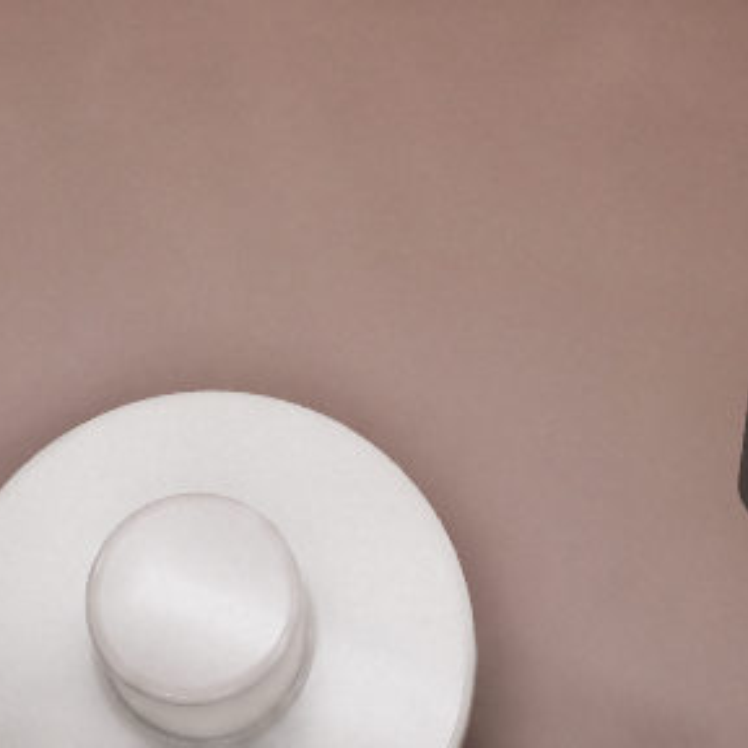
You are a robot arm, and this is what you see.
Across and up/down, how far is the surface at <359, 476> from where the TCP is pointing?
Right 0.6 cm, down 2.7 cm
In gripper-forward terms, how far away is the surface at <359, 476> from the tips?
4.6 cm
